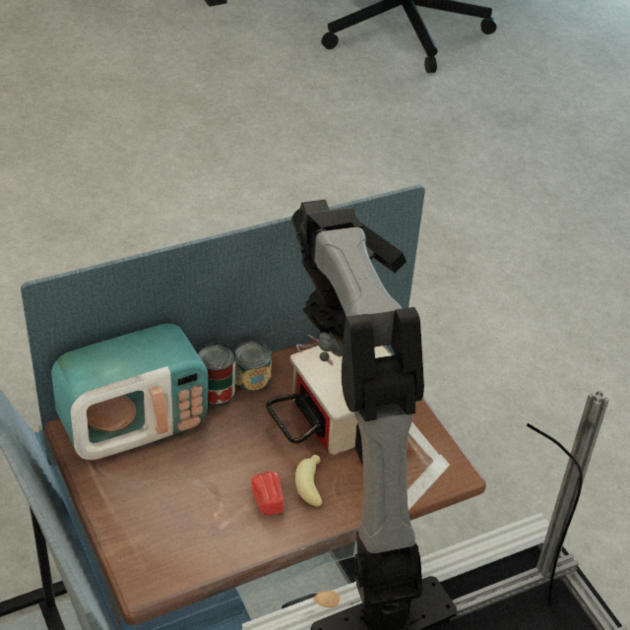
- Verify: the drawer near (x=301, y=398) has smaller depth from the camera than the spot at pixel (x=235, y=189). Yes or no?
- Yes
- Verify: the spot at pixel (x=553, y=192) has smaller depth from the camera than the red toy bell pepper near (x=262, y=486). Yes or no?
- No
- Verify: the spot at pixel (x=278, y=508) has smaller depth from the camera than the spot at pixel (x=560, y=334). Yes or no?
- Yes
